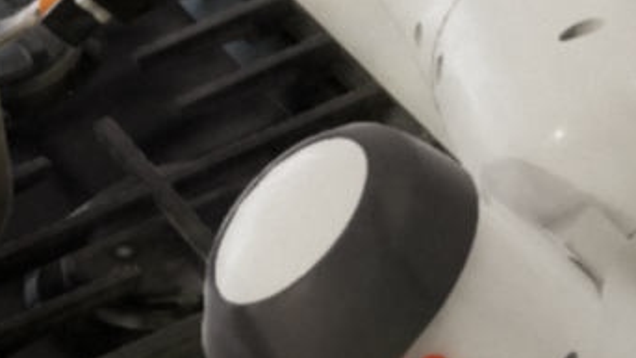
Query: Which of the two, point (227, 164) or point (481, 10), is further from the camera? Answer in a sentence.
Result: In this photo, of point (227, 164) and point (481, 10), the more distant one is point (227, 164).
Query: Which is the far one, point (132, 106) or point (366, 264)? Answer in a sentence.
Result: Of the two, point (132, 106) and point (366, 264), the farther is point (132, 106).
Query: In this picture, how far from the camera is point (280, 23) (m)? Answer in a sentence.
Result: From the look of it, point (280, 23) is 2.38 m from the camera.
Query: What's the z-distance of point (566, 268) from the camera (m)? Answer in a sentence.
Result: From the viewpoint of this photo, point (566, 268) is 1.50 m away.
